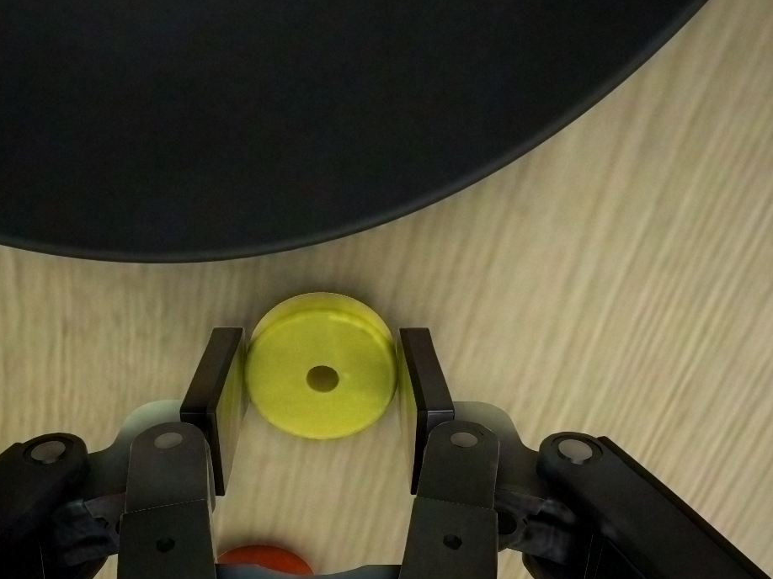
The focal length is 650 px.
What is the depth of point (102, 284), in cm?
16.5
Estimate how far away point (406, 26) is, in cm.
12.1
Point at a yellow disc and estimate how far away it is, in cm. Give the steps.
Pixel: (360, 395)
Edge pixels: (244, 366), (398, 366)
Span in pixels = 398 - 244 = 154 px
True span: about 3.5 cm
Distance = focal length * true span / span in pixels = 650 * 3.5 / 154 = 14.8 cm
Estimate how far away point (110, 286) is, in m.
0.17
